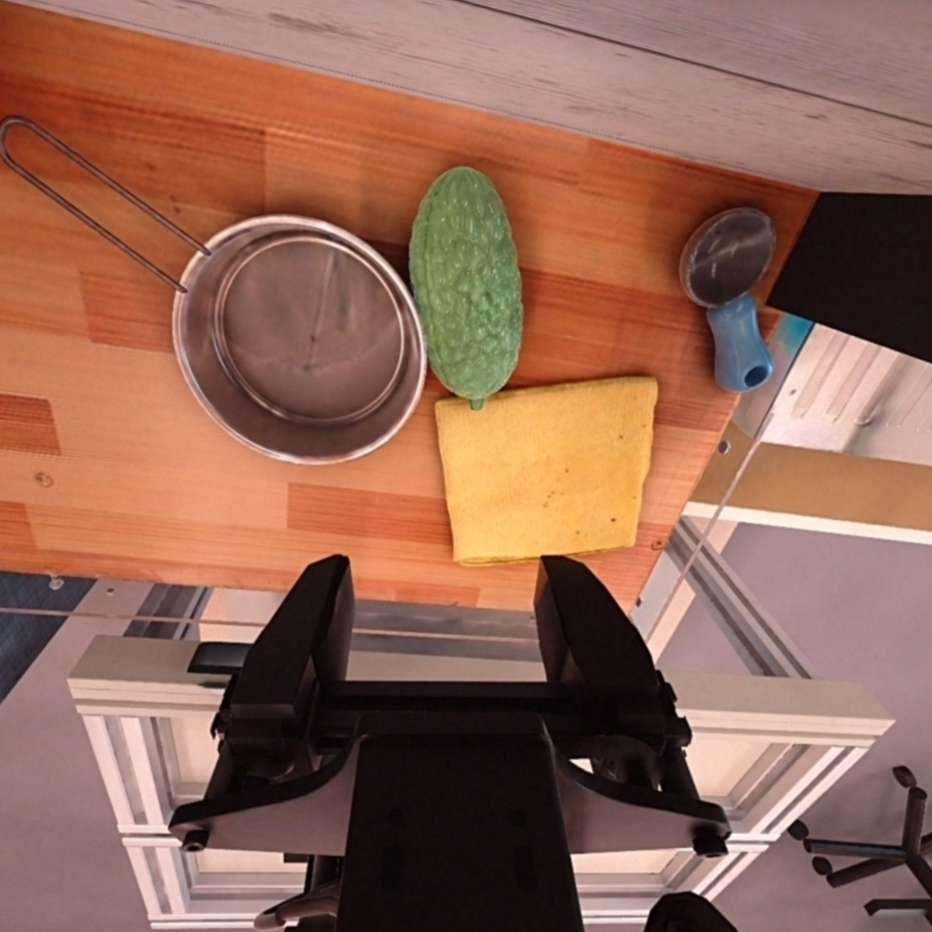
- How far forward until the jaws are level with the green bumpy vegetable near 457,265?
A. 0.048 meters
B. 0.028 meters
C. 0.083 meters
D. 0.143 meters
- C.
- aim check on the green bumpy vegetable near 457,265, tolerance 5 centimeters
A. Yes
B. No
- B.
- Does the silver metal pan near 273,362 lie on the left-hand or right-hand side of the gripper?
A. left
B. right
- A.
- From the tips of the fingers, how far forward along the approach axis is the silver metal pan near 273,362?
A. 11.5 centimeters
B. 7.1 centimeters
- A.
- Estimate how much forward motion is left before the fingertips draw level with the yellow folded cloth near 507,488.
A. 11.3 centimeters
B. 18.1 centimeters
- A.
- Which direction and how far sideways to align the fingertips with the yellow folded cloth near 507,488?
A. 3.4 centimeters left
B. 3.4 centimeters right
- B.
